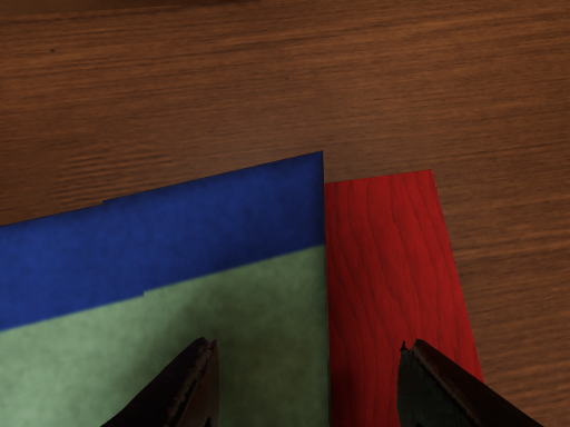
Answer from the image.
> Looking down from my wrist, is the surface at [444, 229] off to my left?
no
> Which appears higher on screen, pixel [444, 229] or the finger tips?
pixel [444, 229]
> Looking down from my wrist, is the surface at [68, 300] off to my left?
yes
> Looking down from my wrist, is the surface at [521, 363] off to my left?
no
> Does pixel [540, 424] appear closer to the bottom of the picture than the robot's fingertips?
yes
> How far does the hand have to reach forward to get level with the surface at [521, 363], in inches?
4.1
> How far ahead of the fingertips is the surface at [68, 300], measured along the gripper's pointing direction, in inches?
1.2
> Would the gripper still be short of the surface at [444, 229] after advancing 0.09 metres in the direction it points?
no
